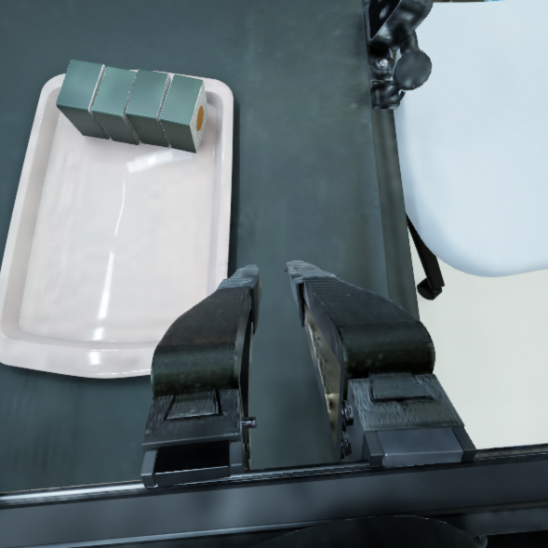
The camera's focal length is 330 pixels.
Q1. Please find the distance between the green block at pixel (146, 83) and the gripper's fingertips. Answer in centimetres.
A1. Estimated at 16.4 cm.

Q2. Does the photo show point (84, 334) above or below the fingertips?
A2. Point (84, 334) appears below the fingertips in the photo.

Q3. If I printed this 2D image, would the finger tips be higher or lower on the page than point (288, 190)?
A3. In the 2D image, the finger tips appear lower than point (288, 190).

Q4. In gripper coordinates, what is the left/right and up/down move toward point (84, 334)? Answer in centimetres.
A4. It's 12.1 cm to the left and 7.6 cm down in the gripper's frame.

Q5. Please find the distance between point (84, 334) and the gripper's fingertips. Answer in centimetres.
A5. Estimated at 14.7 cm.

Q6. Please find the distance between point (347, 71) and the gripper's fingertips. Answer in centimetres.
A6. Estimated at 21.8 cm.

